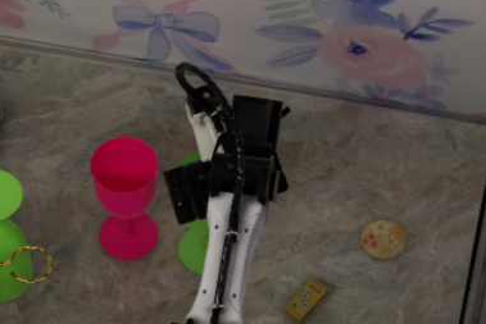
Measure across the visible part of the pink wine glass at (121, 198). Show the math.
Actual size ≈ 6.7 cm
Edge pixels: (97, 198), (152, 198)
Apparent size = 152 − 97 = 55 px
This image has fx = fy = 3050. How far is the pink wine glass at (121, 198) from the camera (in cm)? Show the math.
Depth = focal length × actual size / apparent size = 3050 × 6.7 / 55 = 371.5 cm
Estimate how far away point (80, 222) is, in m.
3.901
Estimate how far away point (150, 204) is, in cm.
391.4
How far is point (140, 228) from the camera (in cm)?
388.6
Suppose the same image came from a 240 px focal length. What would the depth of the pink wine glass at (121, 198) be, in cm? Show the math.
Depth = focal length × actual size / apparent size = 240 × 6.7 / 55 = 29.2 cm
